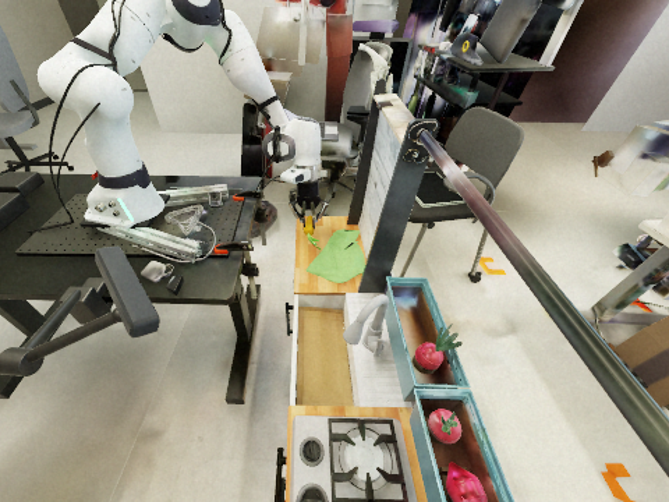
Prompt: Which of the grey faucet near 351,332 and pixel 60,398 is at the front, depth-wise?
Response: That's the grey faucet near 351,332.

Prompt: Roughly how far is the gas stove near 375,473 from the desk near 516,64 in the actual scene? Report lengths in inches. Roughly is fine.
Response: roughly 74 inches

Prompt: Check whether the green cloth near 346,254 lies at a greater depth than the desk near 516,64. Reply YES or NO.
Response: NO.

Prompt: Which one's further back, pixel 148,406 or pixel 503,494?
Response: Pixel 148,406 is more distant.

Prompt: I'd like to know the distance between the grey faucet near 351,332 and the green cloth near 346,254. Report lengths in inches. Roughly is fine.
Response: 16 inches

